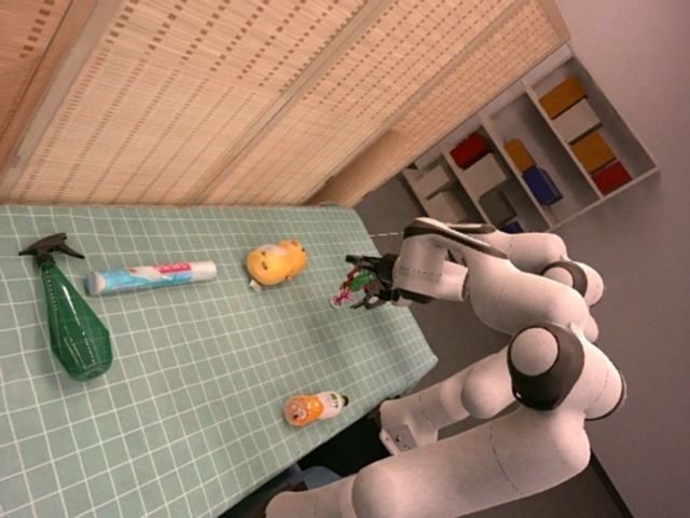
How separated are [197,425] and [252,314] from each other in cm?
33.8

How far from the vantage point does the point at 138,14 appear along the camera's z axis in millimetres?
707

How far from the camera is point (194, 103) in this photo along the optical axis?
3.038 feet

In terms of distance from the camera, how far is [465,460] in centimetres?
68.9

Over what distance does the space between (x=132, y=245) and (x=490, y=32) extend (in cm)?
106.9

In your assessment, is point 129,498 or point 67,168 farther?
point 67,168

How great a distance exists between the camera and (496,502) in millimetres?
678

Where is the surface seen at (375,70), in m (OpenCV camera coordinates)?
(0.076, -0.463, 1.147)

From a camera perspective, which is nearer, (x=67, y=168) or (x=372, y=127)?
(x=67, y=168)

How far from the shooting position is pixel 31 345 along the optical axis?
0.814 m

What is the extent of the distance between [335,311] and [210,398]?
0.565m

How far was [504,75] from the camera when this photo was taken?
5.287 ft

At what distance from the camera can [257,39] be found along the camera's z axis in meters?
0.856

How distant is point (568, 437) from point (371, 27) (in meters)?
0.845

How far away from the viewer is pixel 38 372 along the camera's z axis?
80.0 cm

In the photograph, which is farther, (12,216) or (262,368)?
(262,368)

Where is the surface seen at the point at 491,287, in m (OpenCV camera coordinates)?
(0.249, 0.049, 0.794)
